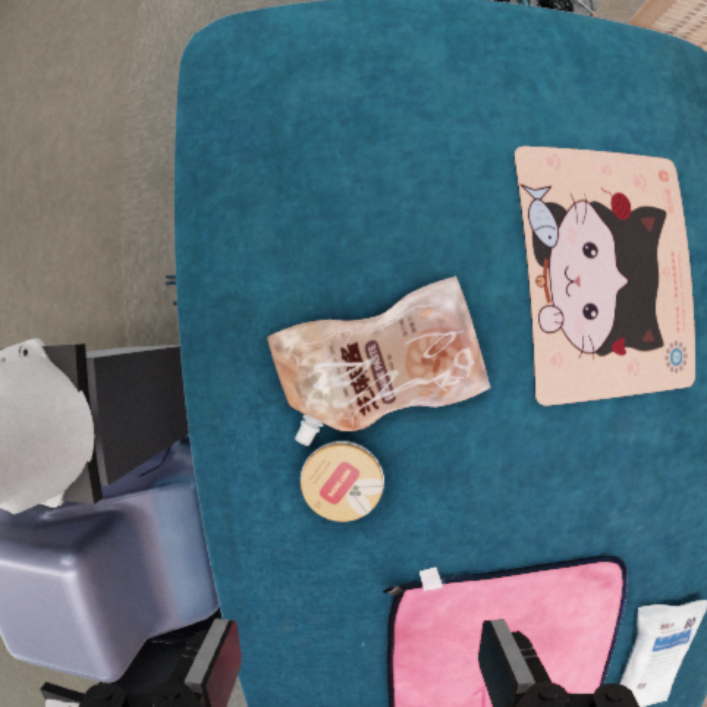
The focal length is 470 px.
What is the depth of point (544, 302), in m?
0.42
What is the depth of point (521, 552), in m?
0.44
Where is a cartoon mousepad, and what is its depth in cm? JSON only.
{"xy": [607, 299], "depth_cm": 42.2}
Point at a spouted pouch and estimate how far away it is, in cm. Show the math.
Location: (307, 363)
Edges: (284, 391), (475, 333)
Span in the image = sqrt((475 - 284)^2 + (391 - 333)^2) = 200 px
True span: about 17.9 cm
Depth = focal length * true span / span in the image = 470 * 17.9 / 200 = 42.1 cm
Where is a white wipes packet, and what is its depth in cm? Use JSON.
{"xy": [663, 643], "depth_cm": 41.7}
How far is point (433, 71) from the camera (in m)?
0.41
